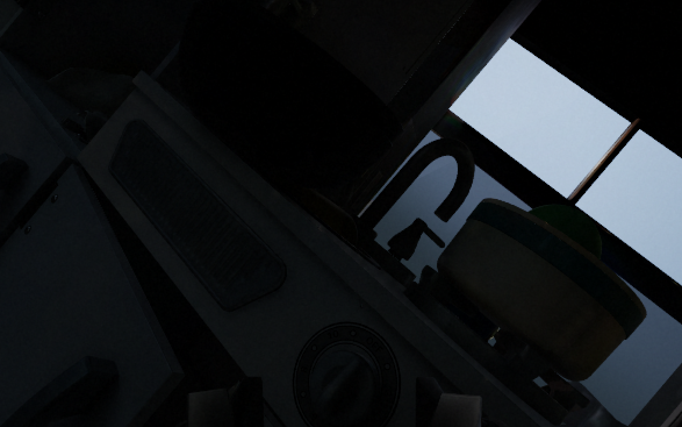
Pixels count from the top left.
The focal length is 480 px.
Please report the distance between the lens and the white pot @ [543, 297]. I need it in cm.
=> 26 cm
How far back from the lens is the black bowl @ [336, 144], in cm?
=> 30 cm
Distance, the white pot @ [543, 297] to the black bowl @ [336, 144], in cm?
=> 15 cm
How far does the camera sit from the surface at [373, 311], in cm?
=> 25 cm
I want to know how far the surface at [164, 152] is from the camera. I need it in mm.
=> 344 mm
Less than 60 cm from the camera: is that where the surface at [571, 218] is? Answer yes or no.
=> yes
